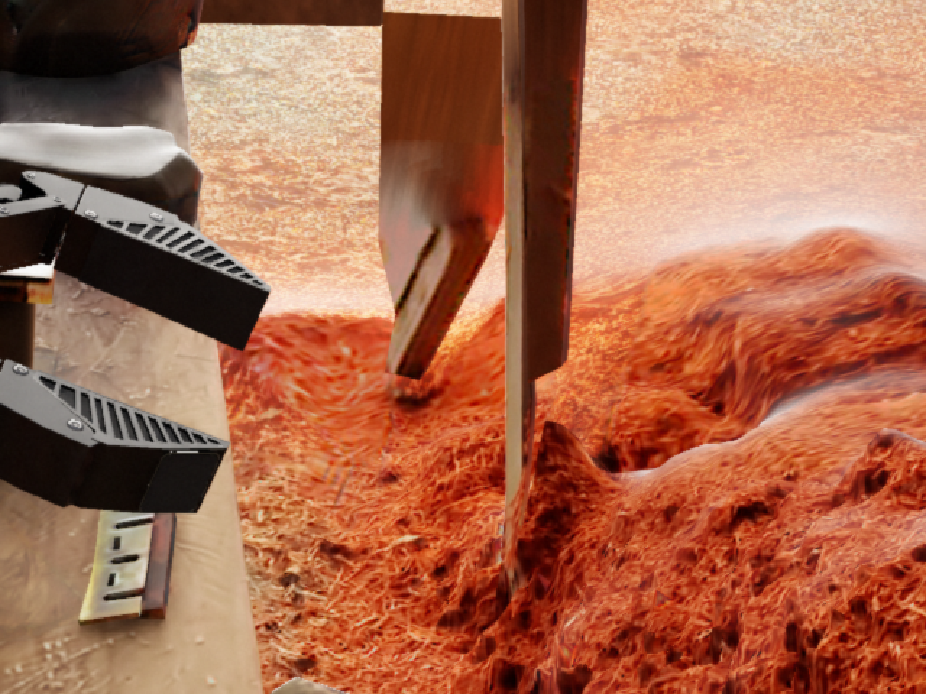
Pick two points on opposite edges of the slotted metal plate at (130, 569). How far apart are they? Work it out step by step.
Actual size ≈ 3.4 cm
Endpoints: (92, 565), (170, 574)
Size in pixels = sqrt((170 - 92)^2 + (574 - 565)^2) = 79 px
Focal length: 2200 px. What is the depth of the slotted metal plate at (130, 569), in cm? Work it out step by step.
Distance from the camera = focal length * actual size / size in pixels = 2200 * 3.4 / 79 = 94.7 cm
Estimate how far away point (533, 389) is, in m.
1.956
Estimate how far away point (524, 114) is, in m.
1.975
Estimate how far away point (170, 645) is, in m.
0.878
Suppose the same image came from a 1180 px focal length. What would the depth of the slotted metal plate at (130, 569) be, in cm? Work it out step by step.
Distance from the camera = focal length * actual size / size in pixels = 1180 * 3.4 / 79 = 50.8 cm
